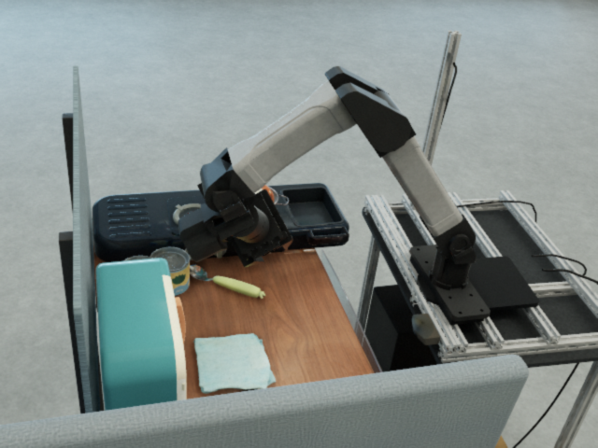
> From the camera's viewpoint, is point x=594, y=296 closer in than the light blue cloth @ x=238, y=365? (Y/N)
N
> How far does the camera sit from the spoon @ x=223, y=282 in centimetres? Reply in plain English.
118.7 cm, roughly.
> distance camera point x=183, y=255
Report lengths in centimetres. Reply in plain English.
I'd estimate 117.8 cm.
> What's the camera depth reading for point x=203, y=208 in centimetres? Reply in plain English.
Estimated at 104.5 cm.
> Tell me the distance from the viewpoint to point x=460, y=358. Report lengths in centimetres. Reply in plain English.
Close to 114.5 cm.
> Point x=300, y=259 vs point x=218, y=236, which is nearer the lens? Reply in plain English.
Point x=218, y=236, I think.
> Depth reading at point x=449, y=240 in centimetres? Reply in plain English.
Point x=449, y=240 sits about 113.1 cm away.
